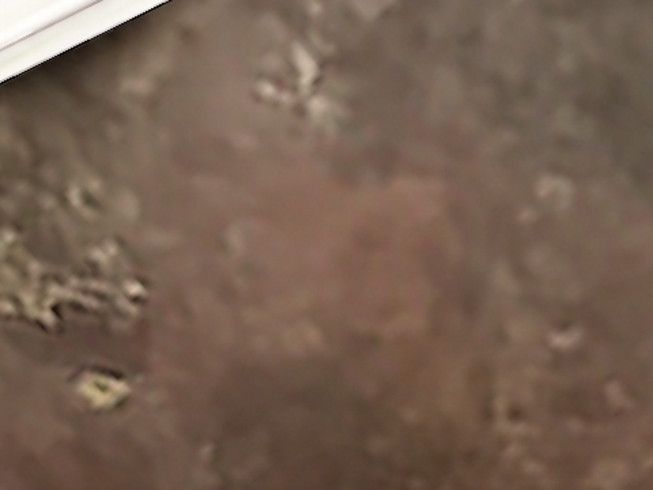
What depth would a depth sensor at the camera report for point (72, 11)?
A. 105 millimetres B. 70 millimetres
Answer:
A. 105 millimetres
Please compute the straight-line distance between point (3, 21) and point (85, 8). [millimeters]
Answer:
9 millimetres
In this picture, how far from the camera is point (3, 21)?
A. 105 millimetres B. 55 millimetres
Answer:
A. 105 millimetres
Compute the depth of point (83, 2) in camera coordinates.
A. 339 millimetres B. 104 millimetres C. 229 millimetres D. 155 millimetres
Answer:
B. 104 millimetres
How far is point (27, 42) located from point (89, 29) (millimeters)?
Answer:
7 millimetres
